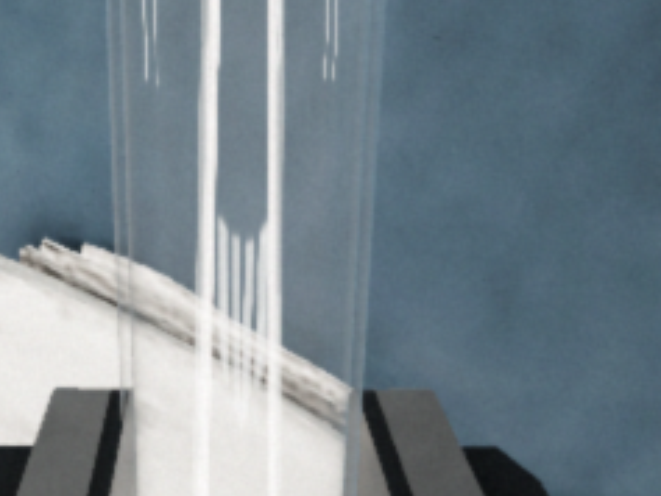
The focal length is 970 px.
how about the spot at <520, 65>, is it farther than 26 cm from the camera
Return a boolean. Answer: False
how about the spot at <461, 87>, is it farther than 10 cm from the camera
Return a boolean. Answer: True
how about the spot at <422, 176>, is it farther than 12 cm from the camera
Return a boolean. Answer: True
how about the spot at <93, 57>, is it farther than 10 cm from the camera
Return a boolean. Answer: True
how about the spot at <567, 79>, is it farther than 10 cm from the camera
Return a boolean. Answer: True
